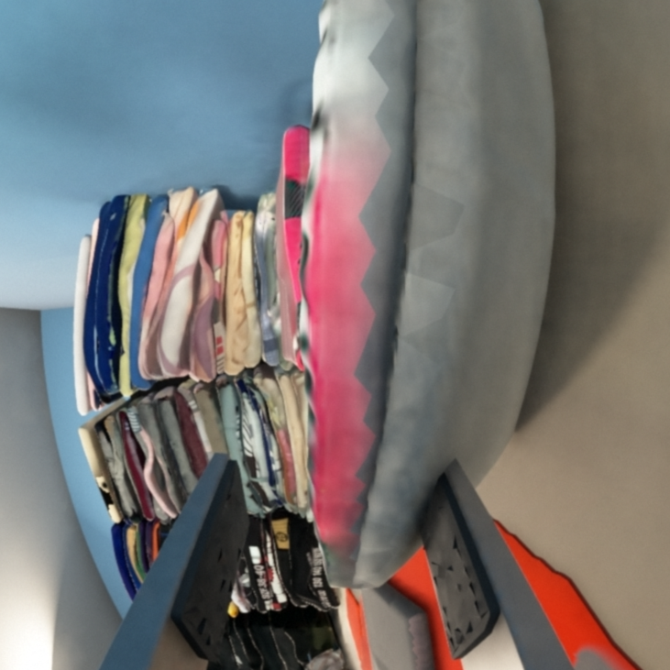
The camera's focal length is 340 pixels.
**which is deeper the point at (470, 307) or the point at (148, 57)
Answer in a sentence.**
I think the point at (148, 57).

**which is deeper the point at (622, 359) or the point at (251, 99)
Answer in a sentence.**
I think the point at (251, 99).

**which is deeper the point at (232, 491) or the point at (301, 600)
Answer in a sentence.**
I think the point at (301, 600).

